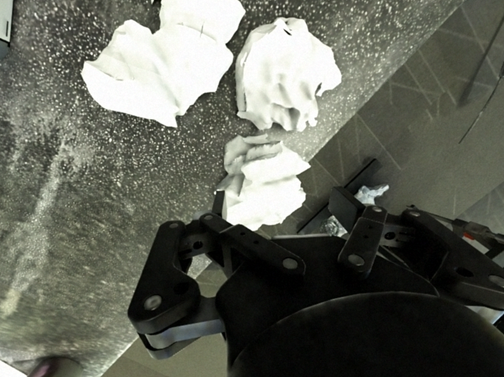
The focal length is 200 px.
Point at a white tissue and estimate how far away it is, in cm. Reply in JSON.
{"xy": [274, 170], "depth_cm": 21.7}
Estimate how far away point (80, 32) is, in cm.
22.3
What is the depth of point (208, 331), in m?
0.07
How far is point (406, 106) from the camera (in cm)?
106.9
